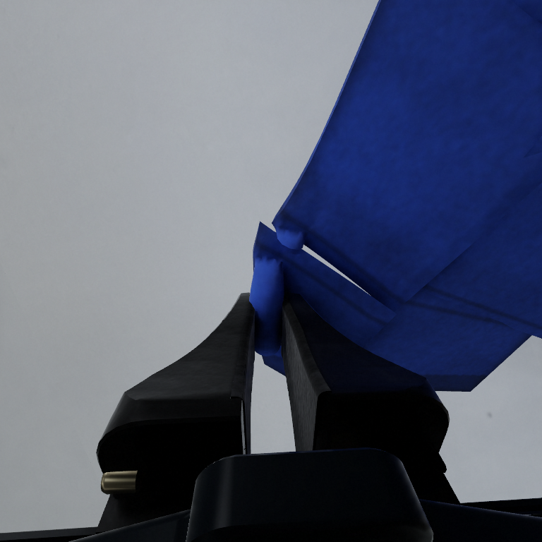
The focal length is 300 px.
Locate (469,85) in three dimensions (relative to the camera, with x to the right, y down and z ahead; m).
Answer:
(0.056, -0.053, 0.084)

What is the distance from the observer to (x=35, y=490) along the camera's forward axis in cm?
59.9

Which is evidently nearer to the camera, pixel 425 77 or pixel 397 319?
pixel 425 77

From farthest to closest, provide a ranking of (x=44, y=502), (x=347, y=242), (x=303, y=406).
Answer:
(x=44, y=502)
(x=347, y=242)
(x=303, y=406)

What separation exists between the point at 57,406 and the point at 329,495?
2.324 feet

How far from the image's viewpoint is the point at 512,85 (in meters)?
0.081

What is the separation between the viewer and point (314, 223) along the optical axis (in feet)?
0.353

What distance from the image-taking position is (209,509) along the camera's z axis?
2.5 centimetres

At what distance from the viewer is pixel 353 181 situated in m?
0.101

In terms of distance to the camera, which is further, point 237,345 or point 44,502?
point 44,502

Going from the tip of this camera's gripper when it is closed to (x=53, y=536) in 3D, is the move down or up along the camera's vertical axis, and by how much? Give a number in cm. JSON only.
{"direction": "down", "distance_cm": 3.1}

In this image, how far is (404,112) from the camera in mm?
91

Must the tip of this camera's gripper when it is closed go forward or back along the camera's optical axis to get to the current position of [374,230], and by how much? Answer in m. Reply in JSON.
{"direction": "back", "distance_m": 0.021}

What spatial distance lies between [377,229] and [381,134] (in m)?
0.030

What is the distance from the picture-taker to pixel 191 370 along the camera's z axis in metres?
0.066

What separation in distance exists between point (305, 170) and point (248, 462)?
0.095 metres

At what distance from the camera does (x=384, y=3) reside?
8.6cm

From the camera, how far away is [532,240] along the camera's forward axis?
97mm

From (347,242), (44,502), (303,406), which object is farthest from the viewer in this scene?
(44,502)

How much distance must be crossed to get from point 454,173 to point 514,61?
3.0cm

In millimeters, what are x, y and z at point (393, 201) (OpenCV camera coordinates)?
(41, -23, 98)

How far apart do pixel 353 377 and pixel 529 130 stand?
3.32 inches

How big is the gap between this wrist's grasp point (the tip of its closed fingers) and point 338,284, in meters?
0.033

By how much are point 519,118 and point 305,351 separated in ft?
0.285

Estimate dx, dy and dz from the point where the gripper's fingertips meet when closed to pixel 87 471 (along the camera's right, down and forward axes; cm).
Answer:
(-35.0, 36.5, 44.2)

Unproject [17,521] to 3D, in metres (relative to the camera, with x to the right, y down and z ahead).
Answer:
(-0.534, 0.527, 0.622)
